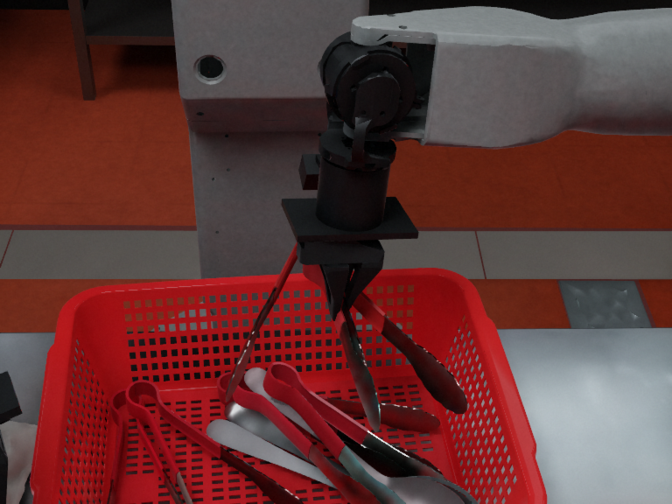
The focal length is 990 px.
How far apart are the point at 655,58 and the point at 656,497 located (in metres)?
0.45

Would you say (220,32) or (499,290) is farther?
(499,290)

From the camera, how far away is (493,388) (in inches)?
36.68

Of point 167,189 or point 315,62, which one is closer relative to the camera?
point 315,62

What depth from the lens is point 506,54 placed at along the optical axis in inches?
29.07

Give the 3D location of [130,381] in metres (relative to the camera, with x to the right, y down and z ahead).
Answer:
(-0.221, 0.139, 1.066)

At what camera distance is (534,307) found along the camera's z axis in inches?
93.60

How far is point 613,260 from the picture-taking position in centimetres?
251.2

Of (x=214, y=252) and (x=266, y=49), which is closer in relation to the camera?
(x=266, y=49)

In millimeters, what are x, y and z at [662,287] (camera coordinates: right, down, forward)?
(808, 88, 2445)

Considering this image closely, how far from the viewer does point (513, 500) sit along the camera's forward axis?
86.5 cm

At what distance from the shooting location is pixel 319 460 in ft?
3.17

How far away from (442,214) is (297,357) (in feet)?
5.18

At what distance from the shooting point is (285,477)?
3.249 ft

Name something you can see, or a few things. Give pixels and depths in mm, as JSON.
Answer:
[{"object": "red basket", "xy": [92, 321], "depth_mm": 1018}, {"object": "metal utensil", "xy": [227, 434], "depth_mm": 1021}]

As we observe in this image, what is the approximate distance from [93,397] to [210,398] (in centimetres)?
13.2

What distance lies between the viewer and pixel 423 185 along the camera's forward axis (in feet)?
9.03

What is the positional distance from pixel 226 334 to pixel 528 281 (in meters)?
1.44
